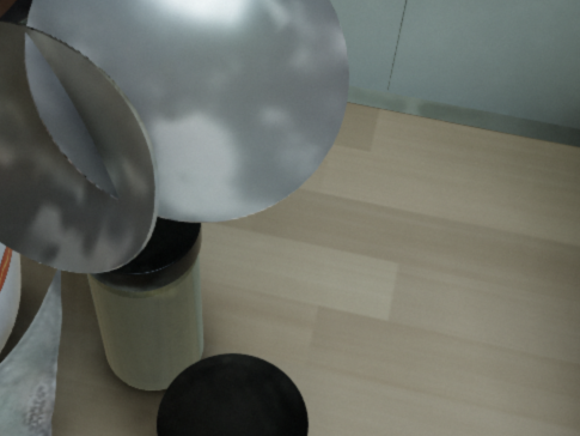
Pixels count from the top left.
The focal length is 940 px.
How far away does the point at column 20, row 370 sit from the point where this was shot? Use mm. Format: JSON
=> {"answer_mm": 387}
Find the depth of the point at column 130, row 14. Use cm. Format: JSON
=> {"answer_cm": 25.8}
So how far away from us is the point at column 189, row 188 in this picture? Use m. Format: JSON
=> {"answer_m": 0.248}
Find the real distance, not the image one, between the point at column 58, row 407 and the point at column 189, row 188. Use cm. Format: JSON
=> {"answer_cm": 21.2}
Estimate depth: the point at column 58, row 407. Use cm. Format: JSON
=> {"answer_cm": 42.1}
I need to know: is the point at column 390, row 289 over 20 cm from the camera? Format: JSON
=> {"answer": true}
